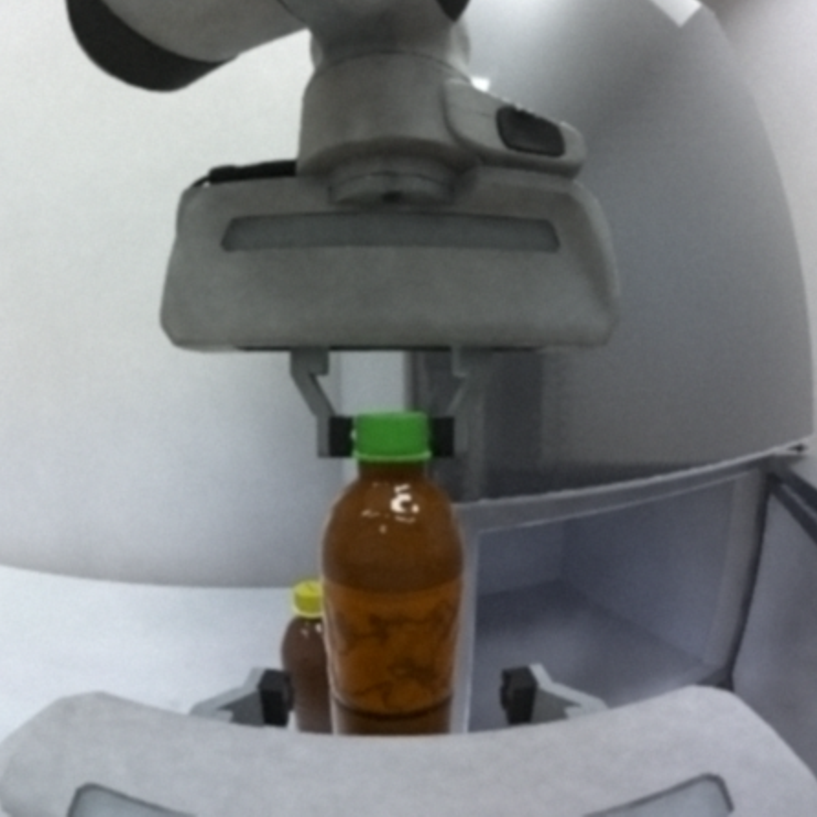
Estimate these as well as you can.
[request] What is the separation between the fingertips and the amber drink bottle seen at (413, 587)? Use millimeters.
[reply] About 41 millimeters from the amber drink bottle seen at (413, 587).
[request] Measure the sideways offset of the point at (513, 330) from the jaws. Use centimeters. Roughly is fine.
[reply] It's 5 centimeters to the right.
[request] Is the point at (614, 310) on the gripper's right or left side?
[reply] Easy: right.
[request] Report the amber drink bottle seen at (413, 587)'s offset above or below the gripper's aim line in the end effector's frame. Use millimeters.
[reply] The TCP, moving up or down in the gripper's own frame to center on the amber drink bottle seen at (413, 587), needs to go 40 millimeters up.
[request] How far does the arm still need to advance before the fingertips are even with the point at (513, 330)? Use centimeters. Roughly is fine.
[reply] 2 centimeters ahead.
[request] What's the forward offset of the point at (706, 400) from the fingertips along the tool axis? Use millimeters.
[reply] About 165 millimeters along the axis.
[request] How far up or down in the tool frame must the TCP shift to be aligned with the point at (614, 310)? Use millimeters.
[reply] The up/down move of the end effector in its own frame that lines it up with the point at (614, 310) is 147 millimeters up.
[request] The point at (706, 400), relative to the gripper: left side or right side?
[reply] Easy: right.
